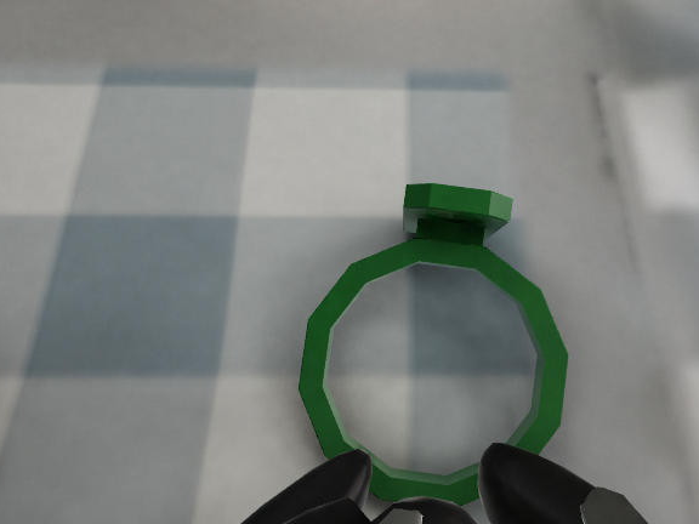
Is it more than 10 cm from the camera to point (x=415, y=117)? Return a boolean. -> true
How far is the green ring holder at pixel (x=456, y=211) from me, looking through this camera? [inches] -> 6.3 in
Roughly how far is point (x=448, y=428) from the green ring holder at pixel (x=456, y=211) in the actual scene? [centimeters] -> 6.6 cm
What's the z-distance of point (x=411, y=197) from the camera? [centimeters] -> 16.5 cm
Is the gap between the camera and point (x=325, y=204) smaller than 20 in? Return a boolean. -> true
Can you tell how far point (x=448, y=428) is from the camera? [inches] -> 7.5 in
